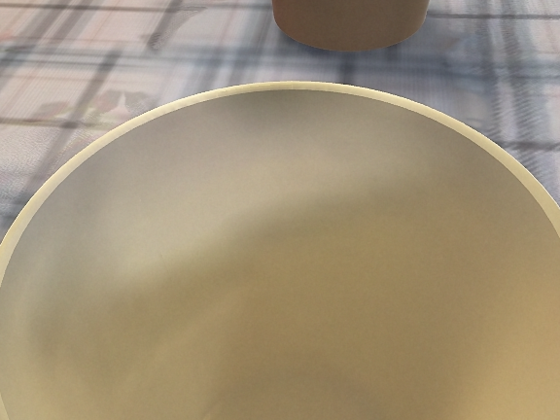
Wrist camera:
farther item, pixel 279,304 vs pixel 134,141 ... pixel 279,304
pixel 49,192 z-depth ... 8 centimetres
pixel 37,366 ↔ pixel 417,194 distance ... 6 centimetres
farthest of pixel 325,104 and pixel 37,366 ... pixel 325,104
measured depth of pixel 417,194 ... 10 centimetres
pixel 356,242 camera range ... 11 centimetres
